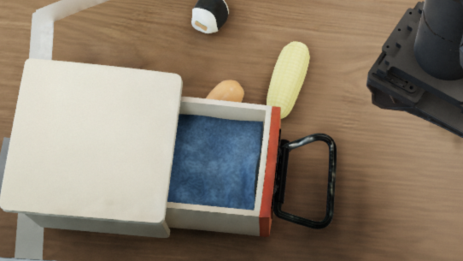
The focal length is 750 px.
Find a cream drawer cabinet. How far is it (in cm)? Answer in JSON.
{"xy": [112, 180], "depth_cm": 69.8}
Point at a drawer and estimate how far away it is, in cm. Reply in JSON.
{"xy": [268, 192], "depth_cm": 72.4}
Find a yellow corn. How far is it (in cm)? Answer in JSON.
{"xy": [284, 77], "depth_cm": 81.5}
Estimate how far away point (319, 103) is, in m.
0.847
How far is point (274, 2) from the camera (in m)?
0.875
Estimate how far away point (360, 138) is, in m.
0.840
